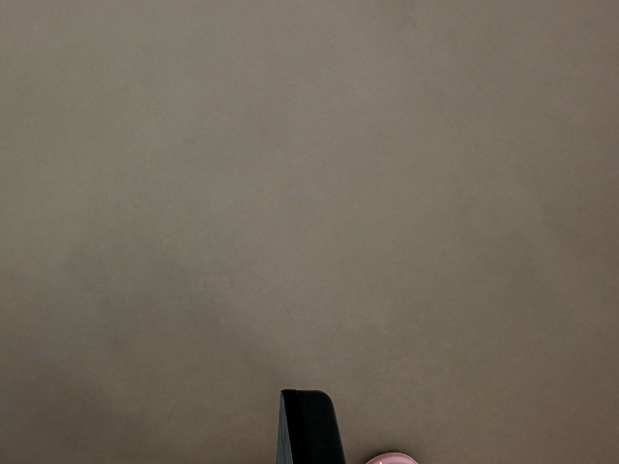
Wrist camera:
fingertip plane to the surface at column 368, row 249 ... 16.9 centimeters
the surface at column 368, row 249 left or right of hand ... right
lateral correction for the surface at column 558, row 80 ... 13.3 centimeters to the right
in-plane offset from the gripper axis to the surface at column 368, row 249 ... 7.3 centimeters to the right / 7.4 centimeters down
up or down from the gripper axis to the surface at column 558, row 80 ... down
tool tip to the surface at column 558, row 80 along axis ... 17.8 centimeters
